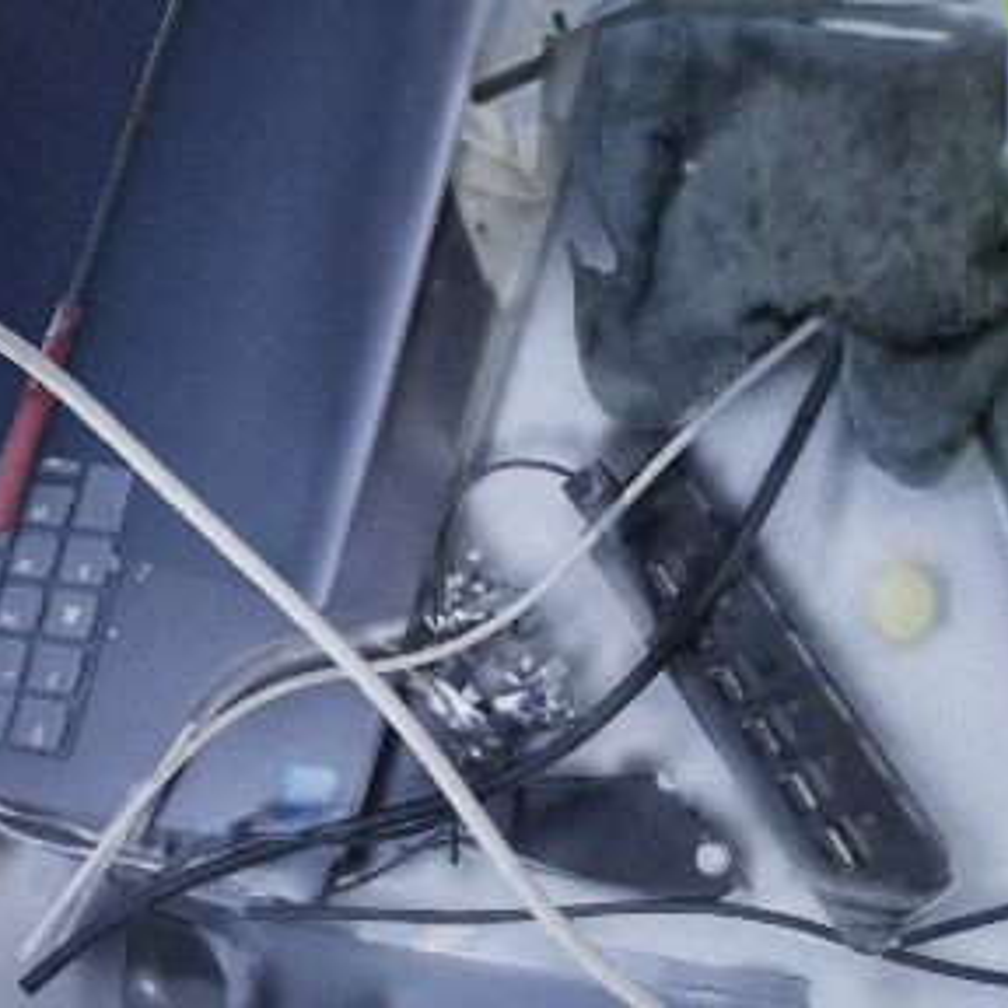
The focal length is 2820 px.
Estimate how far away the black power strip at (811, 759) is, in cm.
80.3
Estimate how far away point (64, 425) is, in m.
0.962
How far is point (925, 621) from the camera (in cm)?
82.9
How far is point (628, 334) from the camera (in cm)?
88.7
